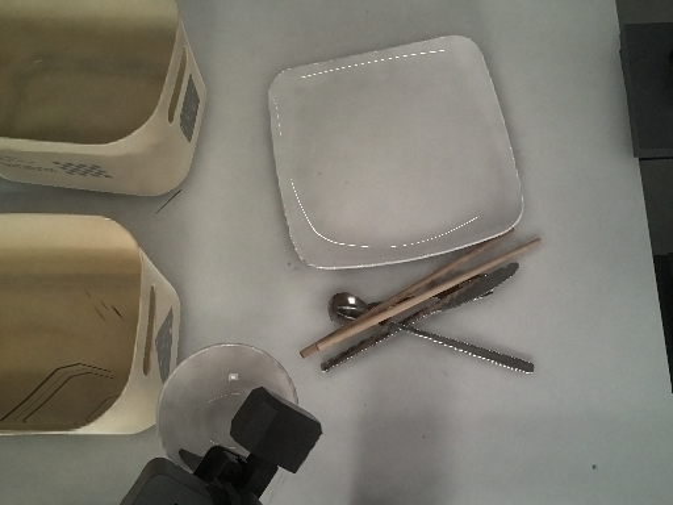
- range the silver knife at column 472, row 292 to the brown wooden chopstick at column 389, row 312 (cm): 8.2
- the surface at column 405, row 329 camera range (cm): 70.6
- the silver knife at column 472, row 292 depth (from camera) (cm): 71.2
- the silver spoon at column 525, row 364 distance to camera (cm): 69.6
